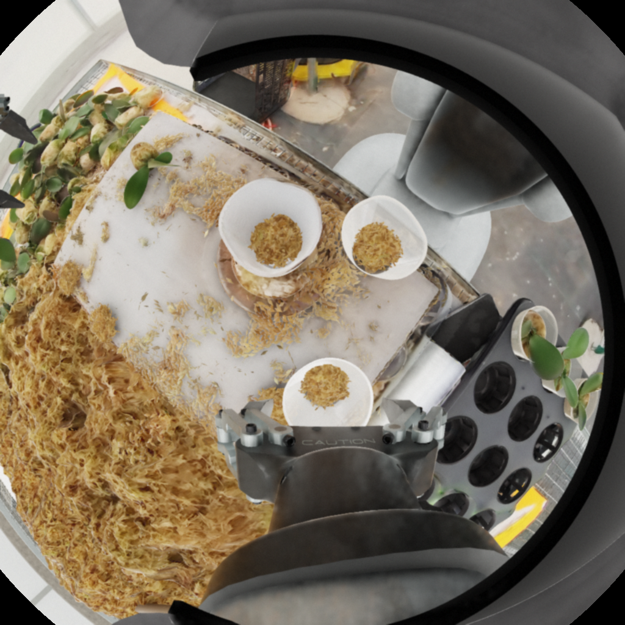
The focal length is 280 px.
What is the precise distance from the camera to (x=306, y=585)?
0.027 metres

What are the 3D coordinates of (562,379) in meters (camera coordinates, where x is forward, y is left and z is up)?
(0.284, -0.366, -0.098)

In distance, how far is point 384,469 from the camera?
73 mm

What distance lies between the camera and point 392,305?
0.302m

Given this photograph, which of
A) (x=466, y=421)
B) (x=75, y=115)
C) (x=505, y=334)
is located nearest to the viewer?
(x=505, y=334)

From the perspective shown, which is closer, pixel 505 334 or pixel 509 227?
pixel 505 334

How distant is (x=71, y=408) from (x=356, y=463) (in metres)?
0.460

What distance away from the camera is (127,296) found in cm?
30.6

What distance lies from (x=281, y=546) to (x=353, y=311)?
0.276 metres

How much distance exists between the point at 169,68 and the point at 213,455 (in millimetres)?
1882

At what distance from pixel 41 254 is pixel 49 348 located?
241 mm

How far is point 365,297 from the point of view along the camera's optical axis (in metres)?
0.300

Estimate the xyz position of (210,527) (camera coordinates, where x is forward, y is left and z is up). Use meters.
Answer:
(0.244, 0.119, -0.251)

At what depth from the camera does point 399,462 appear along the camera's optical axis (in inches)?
3.62

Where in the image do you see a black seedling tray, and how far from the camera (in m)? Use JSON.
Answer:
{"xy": [488, 395], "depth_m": 0.354}

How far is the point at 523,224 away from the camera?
0.993 m

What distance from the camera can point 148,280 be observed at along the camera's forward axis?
306mm

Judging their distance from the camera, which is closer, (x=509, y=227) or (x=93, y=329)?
(x=93, y=329)

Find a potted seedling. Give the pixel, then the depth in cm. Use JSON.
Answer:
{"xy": [527, 333], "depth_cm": 29.0}
